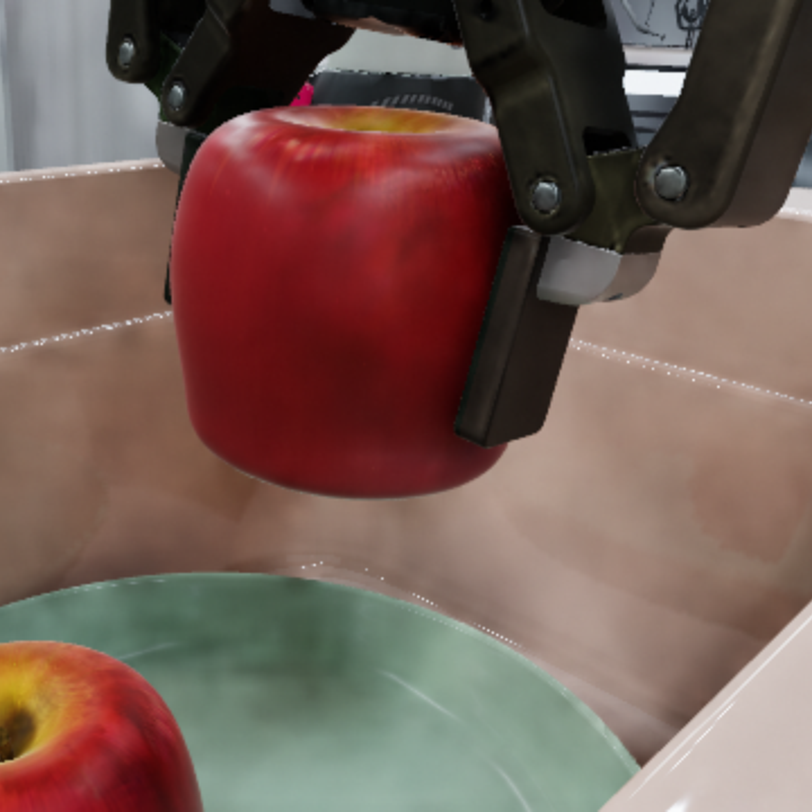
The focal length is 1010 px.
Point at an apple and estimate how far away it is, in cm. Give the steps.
Position in the image: (384, 319)
Endpoints: (171, 287), (484, 313)
Apparent size = √((484 − 171)² + (313 − 287)²) = 314 px
Actual size ≈ 5.7 cm
Distance from the camera = focal length × actual size ÷ apparent size = 1010 × 5.7 ÷ 314 = 18.3 cm
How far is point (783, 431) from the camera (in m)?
0.254
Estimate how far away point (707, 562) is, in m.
0.272
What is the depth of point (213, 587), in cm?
29.7
